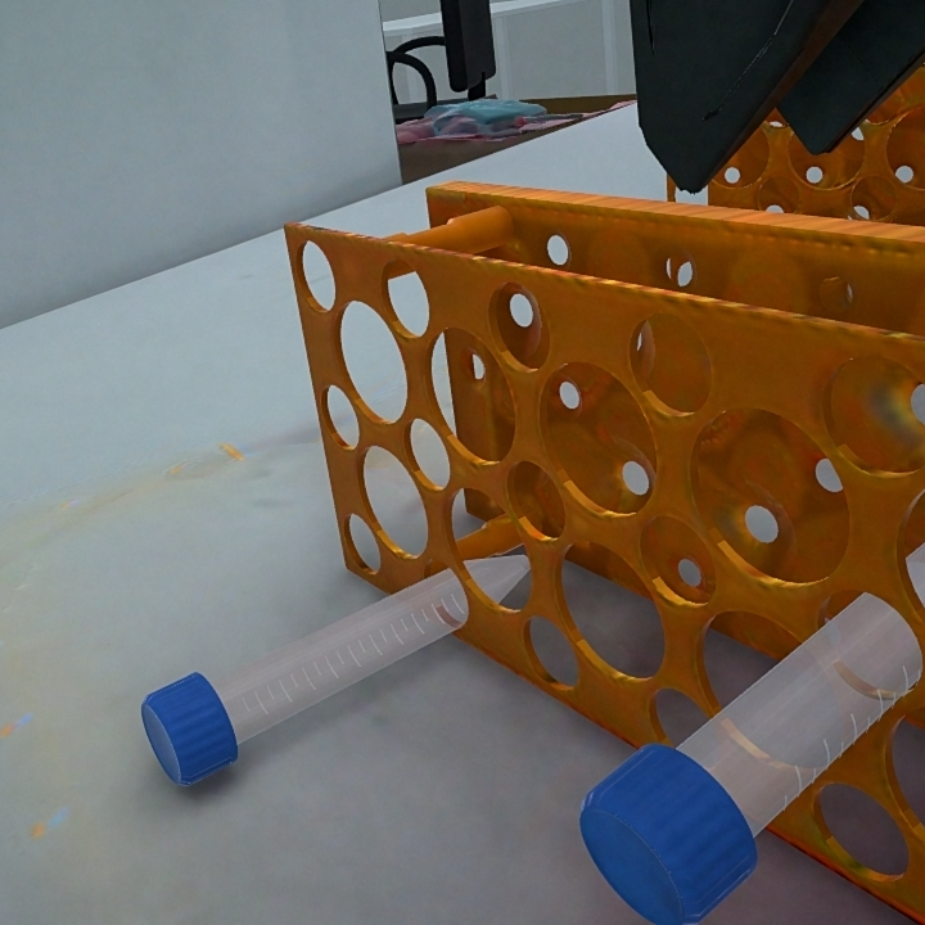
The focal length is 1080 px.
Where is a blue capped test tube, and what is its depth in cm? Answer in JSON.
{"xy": [308, 667], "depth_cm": 24.0}
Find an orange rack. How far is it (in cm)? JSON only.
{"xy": [792, 387], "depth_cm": 16.1}
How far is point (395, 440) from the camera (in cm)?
26.2
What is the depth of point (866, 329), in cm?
14.8
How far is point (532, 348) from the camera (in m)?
0.281
